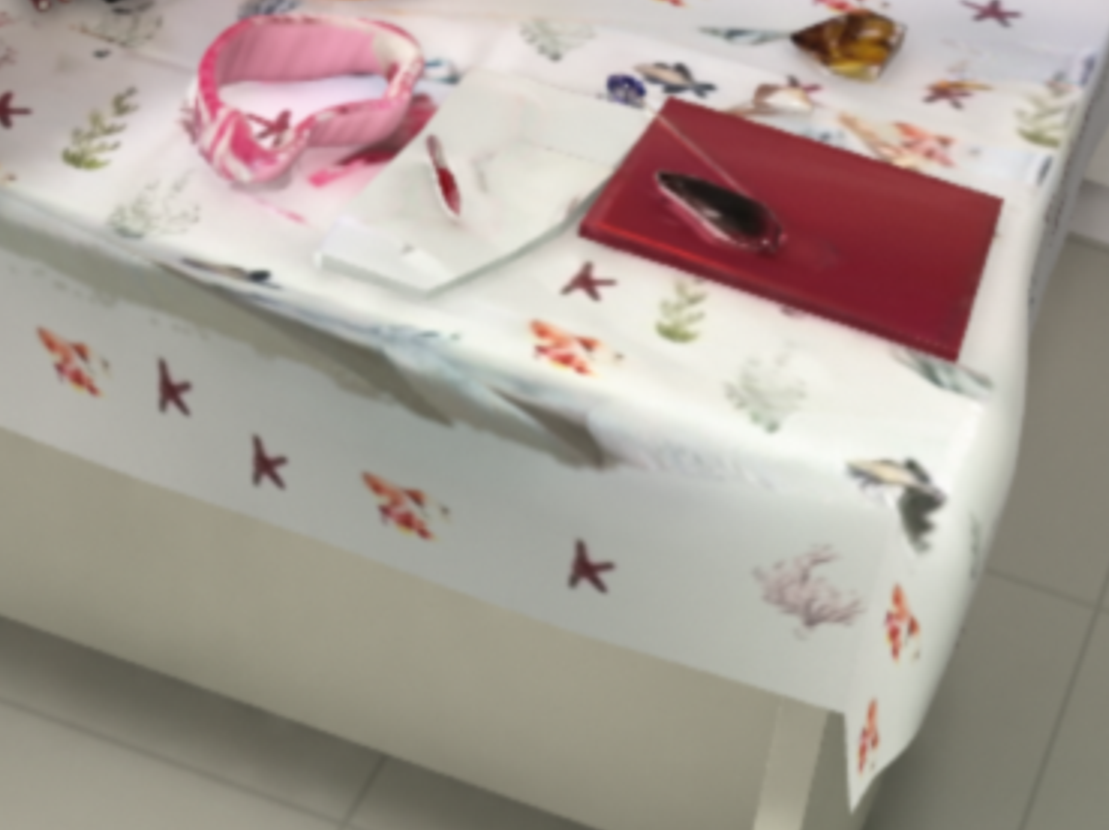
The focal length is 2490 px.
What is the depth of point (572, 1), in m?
1.649
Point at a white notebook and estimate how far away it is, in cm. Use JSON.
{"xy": [515, 142], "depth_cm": 152.4}
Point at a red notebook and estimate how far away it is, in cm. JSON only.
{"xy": [867, 251], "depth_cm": 149.8}
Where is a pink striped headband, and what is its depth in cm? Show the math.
Position in the image: (296, 55)
Opposite edges: (195, 99), (410, 99)
Apparent span = 410 − 195 = 215 px
Physical span ≈ 12.7 cm
Depth = focal length × physical span ÷ apparent span = 2490 × 12.7 ÷ 215 = 147.1 cm
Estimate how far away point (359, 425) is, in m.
1.443
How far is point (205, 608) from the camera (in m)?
2.472
